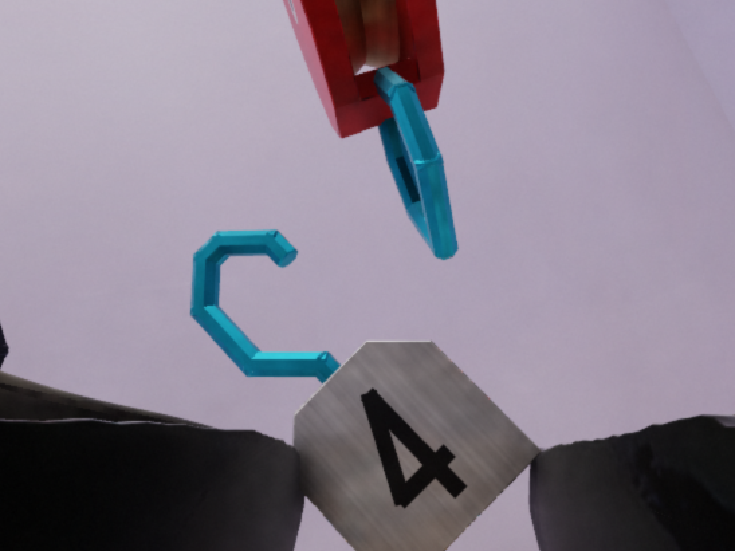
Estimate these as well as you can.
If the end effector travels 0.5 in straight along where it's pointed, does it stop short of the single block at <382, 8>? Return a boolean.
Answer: true
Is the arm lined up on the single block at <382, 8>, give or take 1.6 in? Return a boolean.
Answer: false
